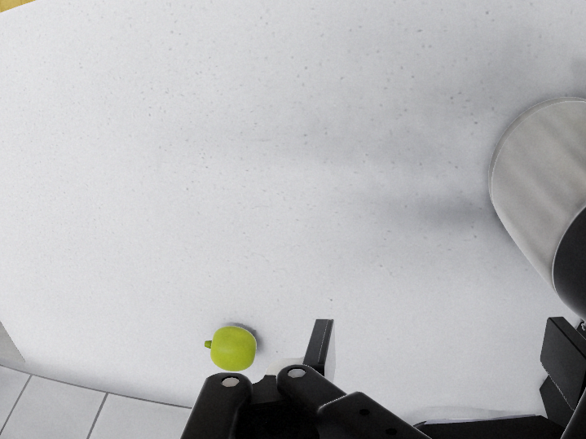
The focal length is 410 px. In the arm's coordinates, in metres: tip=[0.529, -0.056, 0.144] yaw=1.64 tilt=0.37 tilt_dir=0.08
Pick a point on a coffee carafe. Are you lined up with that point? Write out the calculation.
Coffee carafe: pixel (547, 184)
Where the gripper would land: (403, 137)
Gap right in the picture ≈ 0.097 m
Gap up in the picture ≈ 0.006 m (measured in the arm's xy plane; from this camera angle, the point appears below the landing spot)
Picture right, in the arm's axes = (cos(yaw), sin(yaw)) = (cos(1.64), sin(1.64)) = (-0.069, 0.998)
Picture up, in the arm's axes = (-sin(yaw), cos(yaw)) = (-0.998, -0.069)
Move = gap right × picture right + gap up × picture up = 0.097 × (-0.069, 0.998) + 0.006 × (-0.998, -0.069) = (-0.013, 0.096) m
New position = tip + move = (0.529, -0.056) + (-0.013, 0.096) = (0.516, 0.040) m
Distance to move = √((-0.013)² + 0.096²) = 0.097 m
Lined up (within 0.02 m)? 0.097 ≥ 0.02, so no
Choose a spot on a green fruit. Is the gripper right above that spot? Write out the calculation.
Green fruit: pixel (235, 344)
Where the gripper would land: (403, 137)
Gap right in the picture ≈ -0.184 m
Gap up in the picture ≈ -0.231 m
Picture right, in the arm's axes = (cos(yaw), sin(yaw)) = (cos(1.64), sin(1.64)) = (-0.069, 0.998)
Picture up, in the arm's axes = (-sin(yaw), cos(yaw)) = (-0.998, -0.069)
Move = gap right × picture right + gap up × picture up = -0.184 × (-0.069, 0.998) + (-0.231) × (-0.998, -0.069) = (0.243, -0.168) m
New position = tip + move = (0.529, -0.056) + (0.243, -0.168) = (0.772, -0.224) m
Distance to move = √(0.243² + (-0.168)²) = 0.295 m
Lined up (within 0.02 m)? 0.295 ≥ 0.02, so no
